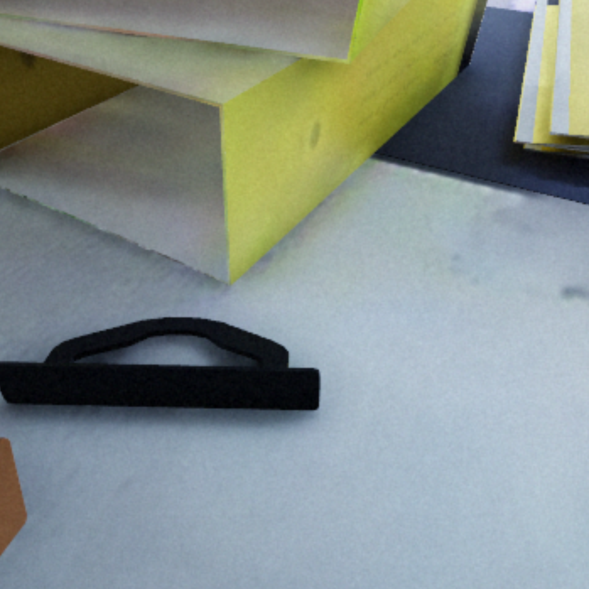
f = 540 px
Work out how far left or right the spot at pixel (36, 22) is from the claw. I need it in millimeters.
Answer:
left by 68 mm
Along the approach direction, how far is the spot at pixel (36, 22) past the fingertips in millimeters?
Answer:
98 mm
